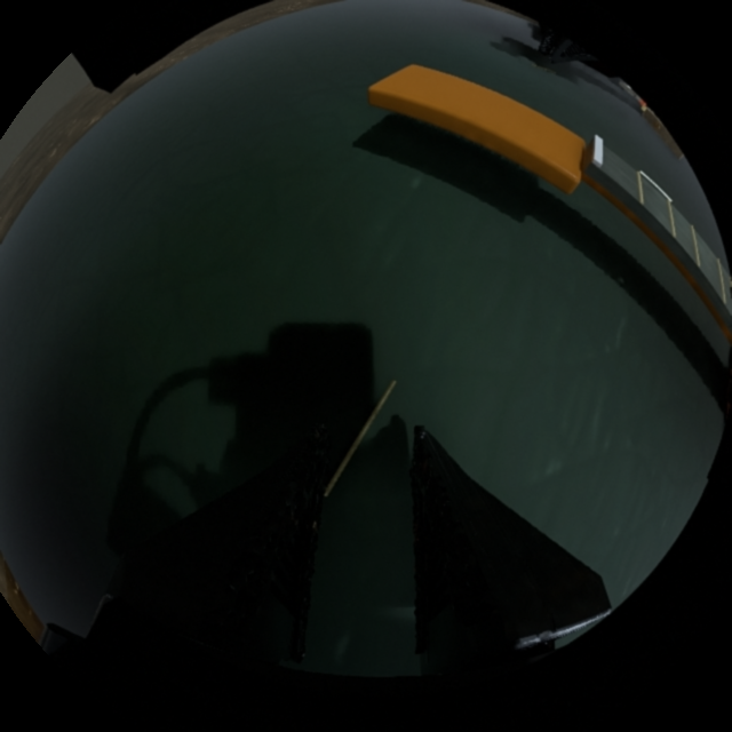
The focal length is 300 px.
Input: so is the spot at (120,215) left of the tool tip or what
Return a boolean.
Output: true
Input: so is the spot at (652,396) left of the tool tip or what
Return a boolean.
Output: false
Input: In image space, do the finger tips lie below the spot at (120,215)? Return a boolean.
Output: true
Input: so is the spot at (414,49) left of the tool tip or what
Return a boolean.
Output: false
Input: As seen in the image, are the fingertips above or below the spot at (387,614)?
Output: above
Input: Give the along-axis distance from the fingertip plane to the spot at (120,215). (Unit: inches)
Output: around 4.1 in
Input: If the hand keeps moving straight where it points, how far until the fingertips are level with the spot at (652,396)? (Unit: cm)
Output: around 2.8 cm
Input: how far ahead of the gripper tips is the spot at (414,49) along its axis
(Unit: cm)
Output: around 29.2 cm
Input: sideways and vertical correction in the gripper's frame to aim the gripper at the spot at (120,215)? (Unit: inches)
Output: 7.7 in to the left, 3.8 in up
